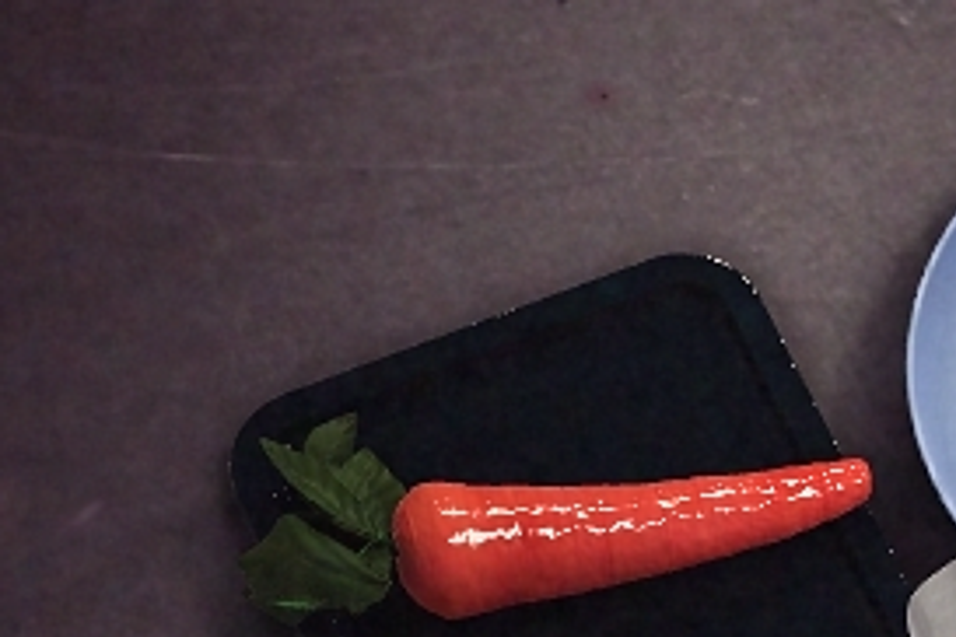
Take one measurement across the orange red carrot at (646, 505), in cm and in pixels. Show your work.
Real span ≈ 16.6 cm
Edge pixels: (277, 521), (867, 496)
Span in pixels = sqrt((867 - 277)^2 + (521 - 496)^2) = 591 px
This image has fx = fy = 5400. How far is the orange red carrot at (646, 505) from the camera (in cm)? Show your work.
Distance = focal length * real span / span in pixels = 5400 * 16.6 / 591 = 151.7 cm
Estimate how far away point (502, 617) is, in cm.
152.7
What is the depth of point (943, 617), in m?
1.217
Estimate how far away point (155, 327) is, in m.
1.570
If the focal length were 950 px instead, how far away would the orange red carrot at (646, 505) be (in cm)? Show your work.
Distance = focal length * real span / span in pixels = 950 * 16.6 / 591 = 26.7 cm
